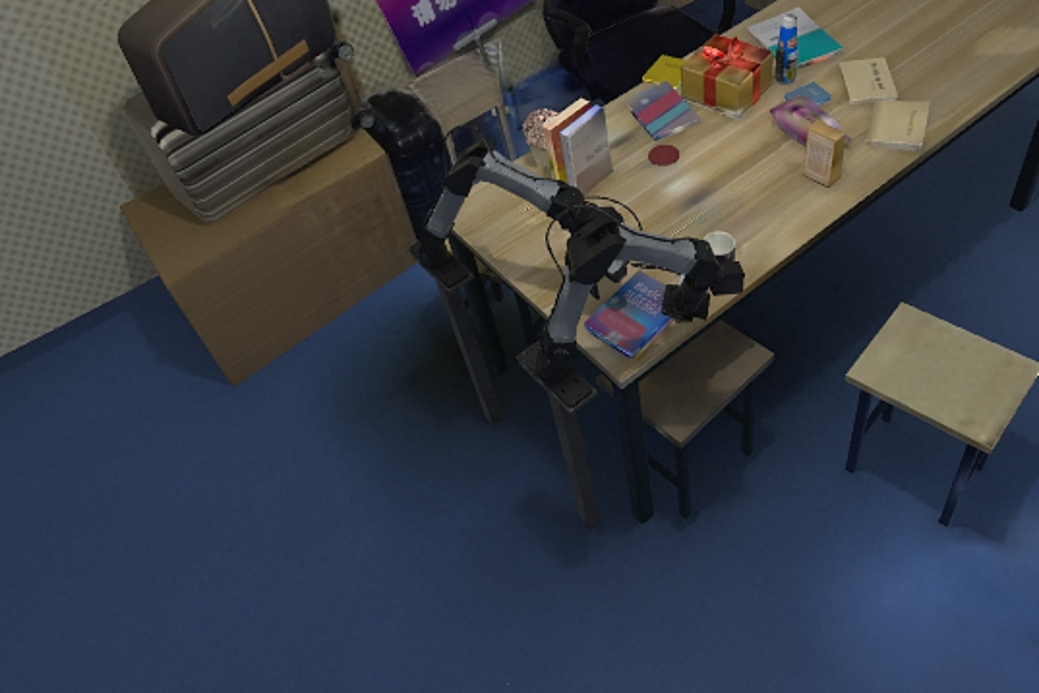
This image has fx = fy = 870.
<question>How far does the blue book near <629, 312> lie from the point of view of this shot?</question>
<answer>Somewhere near 2.09 m.</answer>
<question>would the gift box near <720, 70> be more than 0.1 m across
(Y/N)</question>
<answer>Y</answer>
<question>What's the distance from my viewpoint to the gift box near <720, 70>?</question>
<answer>Its depth is about 2.52 m.</answer>
